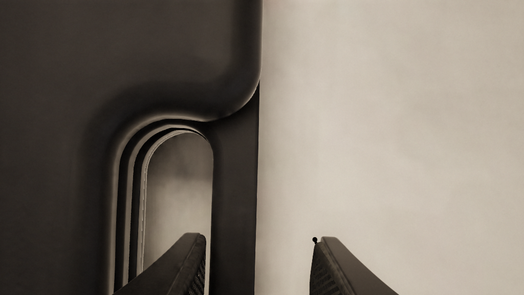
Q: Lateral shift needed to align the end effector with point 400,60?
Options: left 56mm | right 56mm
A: right 56mm
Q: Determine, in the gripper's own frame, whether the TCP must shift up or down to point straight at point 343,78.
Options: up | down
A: up
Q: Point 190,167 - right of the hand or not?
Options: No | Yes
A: No
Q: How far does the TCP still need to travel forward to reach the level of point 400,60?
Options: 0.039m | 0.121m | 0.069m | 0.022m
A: 0.069m
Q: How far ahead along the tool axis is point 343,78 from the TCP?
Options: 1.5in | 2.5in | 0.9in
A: 2.5in
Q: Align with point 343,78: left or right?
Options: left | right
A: right
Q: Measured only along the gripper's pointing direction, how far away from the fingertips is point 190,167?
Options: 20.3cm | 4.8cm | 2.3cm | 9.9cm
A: 4.8cm
